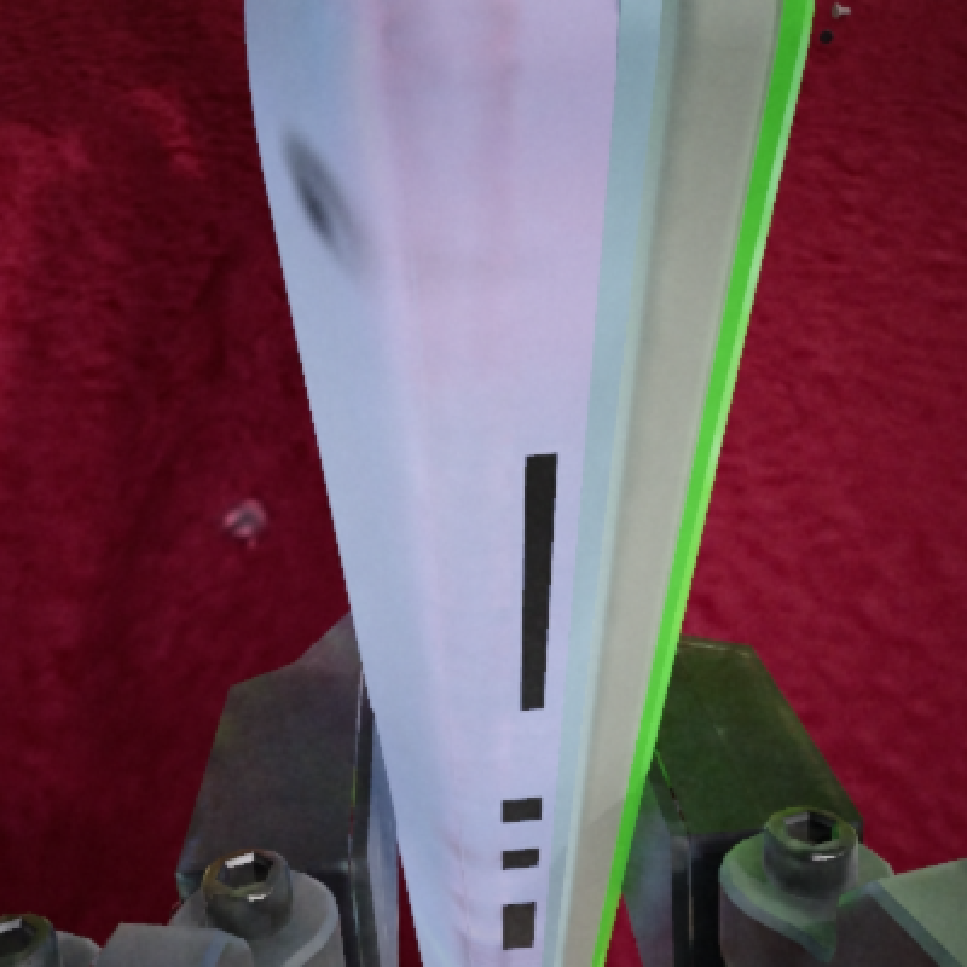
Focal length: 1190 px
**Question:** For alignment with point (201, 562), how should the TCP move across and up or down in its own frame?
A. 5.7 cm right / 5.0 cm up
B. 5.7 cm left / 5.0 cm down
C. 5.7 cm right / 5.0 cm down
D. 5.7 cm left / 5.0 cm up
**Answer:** B

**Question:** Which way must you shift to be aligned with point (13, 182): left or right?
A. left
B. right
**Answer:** A

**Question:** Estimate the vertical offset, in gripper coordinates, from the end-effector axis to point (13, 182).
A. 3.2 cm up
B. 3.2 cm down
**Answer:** A

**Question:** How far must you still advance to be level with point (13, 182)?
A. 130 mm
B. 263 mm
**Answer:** B

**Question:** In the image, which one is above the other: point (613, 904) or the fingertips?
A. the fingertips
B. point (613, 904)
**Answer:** A

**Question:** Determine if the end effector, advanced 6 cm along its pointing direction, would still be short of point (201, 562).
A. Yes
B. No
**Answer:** A

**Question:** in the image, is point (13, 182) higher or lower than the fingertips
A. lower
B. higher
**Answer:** B

